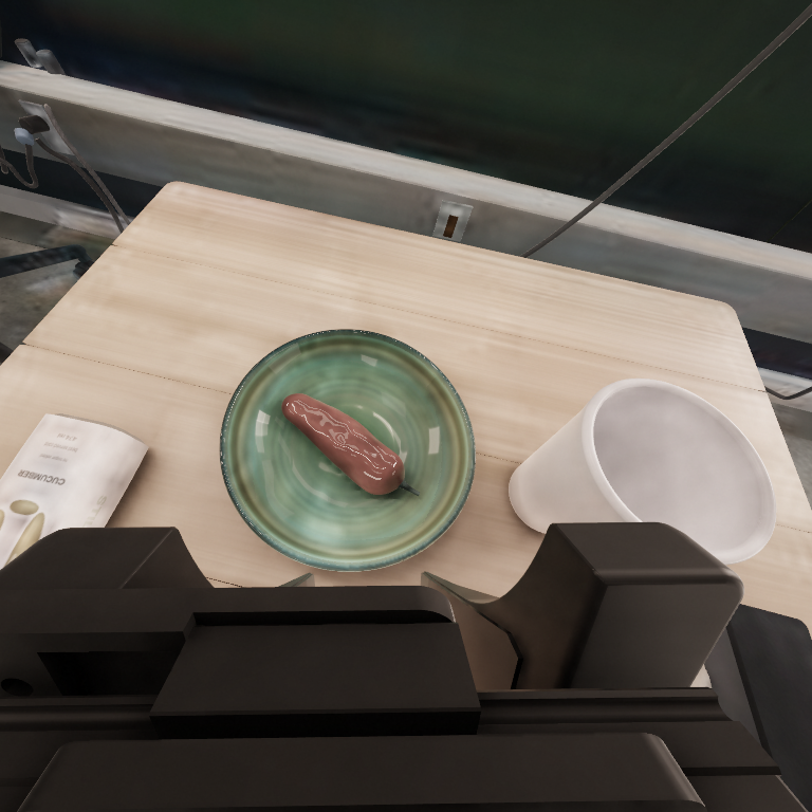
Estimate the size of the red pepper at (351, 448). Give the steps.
Real size ≈ 12.2 cm
Edges: (289, 395), (399, 488)
Size in the image = sqrt((399 - 289)^2 + (488 - 395)^2) = 144 px
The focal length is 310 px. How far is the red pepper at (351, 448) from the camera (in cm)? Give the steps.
Depth = focal length * real size / size in the image = 310 * 12.2 / 144 = 26.3 cm
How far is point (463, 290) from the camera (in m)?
0.397
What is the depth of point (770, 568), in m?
0.280
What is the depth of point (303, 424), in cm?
26.5
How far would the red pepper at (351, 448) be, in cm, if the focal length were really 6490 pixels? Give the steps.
Depth = focal length * real size / size in the image = 6490 * 12.2 / 144 = 549.8 cm
